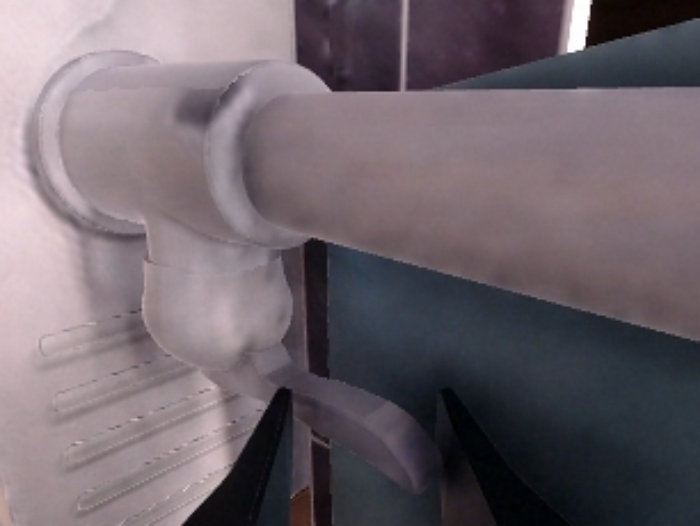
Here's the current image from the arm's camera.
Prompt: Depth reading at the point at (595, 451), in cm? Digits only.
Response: 9.3

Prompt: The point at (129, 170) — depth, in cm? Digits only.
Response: 10.5

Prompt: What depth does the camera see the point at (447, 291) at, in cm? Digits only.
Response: 11.4

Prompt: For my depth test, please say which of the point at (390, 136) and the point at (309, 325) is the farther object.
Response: point at (309, 325)

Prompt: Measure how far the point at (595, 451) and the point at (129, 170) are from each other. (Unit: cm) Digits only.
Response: 10.8

